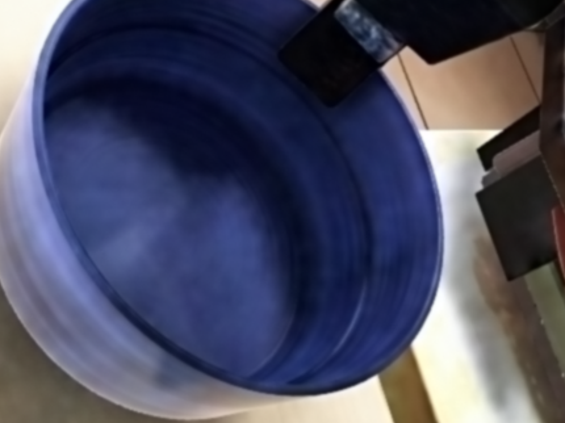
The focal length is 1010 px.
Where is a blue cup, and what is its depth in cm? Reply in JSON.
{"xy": [112, 175], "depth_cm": 26.2}
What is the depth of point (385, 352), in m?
0.224
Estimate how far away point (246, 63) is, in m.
0.278
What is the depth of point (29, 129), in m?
0.204
